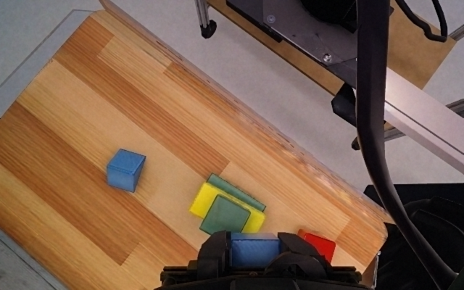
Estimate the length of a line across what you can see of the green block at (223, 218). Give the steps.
Physical size ≈ 2.9 cm
Edges: (208, 210), (242, 229)
Apparent size = √((242 - 208)² + (229 - 210)²) = 39 px
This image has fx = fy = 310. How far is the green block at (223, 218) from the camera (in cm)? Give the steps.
Depth = focal length × physical size / apparent size = 310 × 2.9 / 39 = 23.1 cm
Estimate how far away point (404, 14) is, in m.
0.735
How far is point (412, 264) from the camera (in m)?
0.451
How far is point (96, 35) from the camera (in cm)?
34.5
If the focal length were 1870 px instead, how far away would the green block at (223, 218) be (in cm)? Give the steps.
Depth = focal length × physical size / apparent size = 1870 × 2.9 / 39 = 139.1 cm
